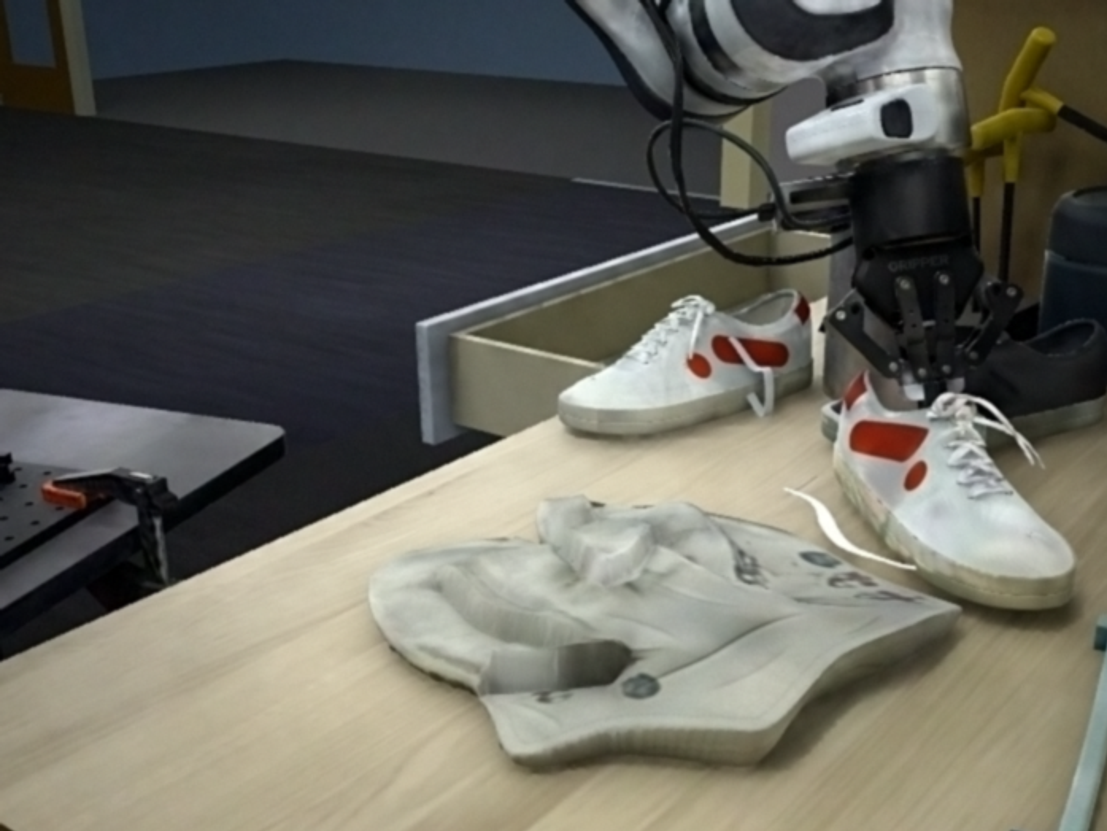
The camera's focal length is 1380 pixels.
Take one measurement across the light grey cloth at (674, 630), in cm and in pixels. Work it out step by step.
Actual size ~ 29.9 cm
Endpoints: (379, 630), (948, 630)
Apparent size = 948 - 379 = 569 px
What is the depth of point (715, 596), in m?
0.73
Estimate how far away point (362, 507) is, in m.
0.92
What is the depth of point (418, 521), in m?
0.90
